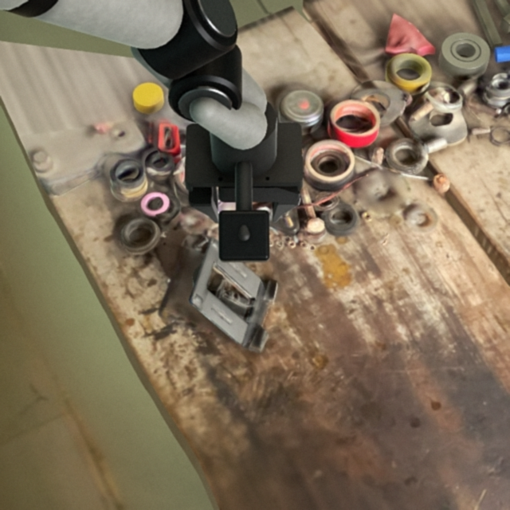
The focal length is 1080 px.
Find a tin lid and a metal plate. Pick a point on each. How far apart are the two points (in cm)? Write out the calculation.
Tin lid: at (297, 107), depth ≈ 110.6 cm
Metal plate: at (435, 134), depth ≈ 110.6 cm
Offset across the image ≈ 14.4 cm
Depth offset = 110.6 - 110.6 = 0.0 cm
Total distance = sqrt(offset across the image^2 + depth offset^2) = sqrt(14.4^2 + 0.0^2) = 14.4 cm
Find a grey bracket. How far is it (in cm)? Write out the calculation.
Position in the image: (219, 284)
Edge pixels: (195, 269), (265, 318)
Span in the image = sqrt((265 - 195)^2 + (318 - 269)^2) = 85 px
True span ≈ 8.0 cm
Distance = focal length * true span / span in the image = 1080 * 8.0 / 85 = 101.6 cm
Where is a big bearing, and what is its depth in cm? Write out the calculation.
Position in the image: (465, 40)
Edge pixels: (440, 50), (488, 62)
Span in the image = sqrt((488 - 440)^2 + (62 - 50)^2) = 49 px
True span ≈ 5.2 cm
Distance = focal length * true span / span in the image = 1080 * 5.2 / 49 = 114.6 cm
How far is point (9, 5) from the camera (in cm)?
65.6
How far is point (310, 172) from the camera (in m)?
1.068
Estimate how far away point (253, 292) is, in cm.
100.2
